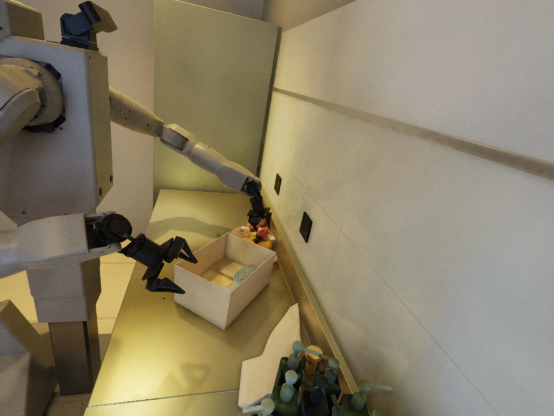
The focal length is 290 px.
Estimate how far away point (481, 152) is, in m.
0.433
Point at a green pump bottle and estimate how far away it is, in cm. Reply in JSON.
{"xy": [357, 403], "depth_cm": 55.0}
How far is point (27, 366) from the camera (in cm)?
107.4
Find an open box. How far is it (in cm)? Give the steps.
Position in the image: (221, 264)
Endpoints: (198, 314), (241, 238)
Span in pixels = √((241 - 198)² + (314 - 238)²) = 87 px
Actual span ≈ 32.7 cm
Depth = focal length · actual span / span in pixels = 290 · 32.7 / 87 = 109.0 cm
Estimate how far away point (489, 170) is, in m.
0.425
